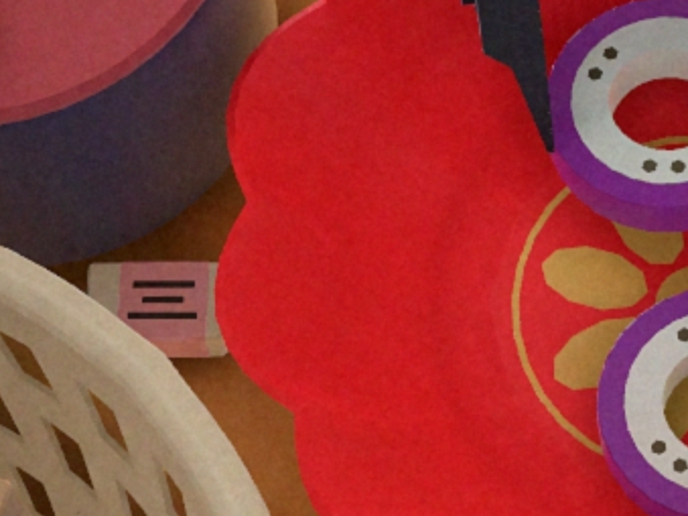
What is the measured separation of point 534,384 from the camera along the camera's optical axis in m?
0.822

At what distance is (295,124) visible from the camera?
806 millimetres

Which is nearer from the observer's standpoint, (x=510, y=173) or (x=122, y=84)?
(x=122, y=84)

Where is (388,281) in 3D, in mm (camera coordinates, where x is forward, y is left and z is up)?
(820, -10, -5)

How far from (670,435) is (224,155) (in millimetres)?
119

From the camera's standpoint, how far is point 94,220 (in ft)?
2.715

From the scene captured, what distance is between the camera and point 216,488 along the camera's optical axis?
0.740 meters

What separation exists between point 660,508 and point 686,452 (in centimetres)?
1.3

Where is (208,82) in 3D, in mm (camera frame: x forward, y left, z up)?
(810, 29, 37)

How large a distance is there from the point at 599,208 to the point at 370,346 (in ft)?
0.187

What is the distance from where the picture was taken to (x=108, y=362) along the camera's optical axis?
753 millimetres

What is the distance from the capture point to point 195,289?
2.718 ft

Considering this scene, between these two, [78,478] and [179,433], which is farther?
[78,478]

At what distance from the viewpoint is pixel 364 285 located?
0.814 metres

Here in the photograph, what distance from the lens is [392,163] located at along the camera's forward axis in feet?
2.710

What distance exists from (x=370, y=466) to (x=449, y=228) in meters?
0.074

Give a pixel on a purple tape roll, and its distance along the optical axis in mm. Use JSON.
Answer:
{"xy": [640, 202], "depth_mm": 805}
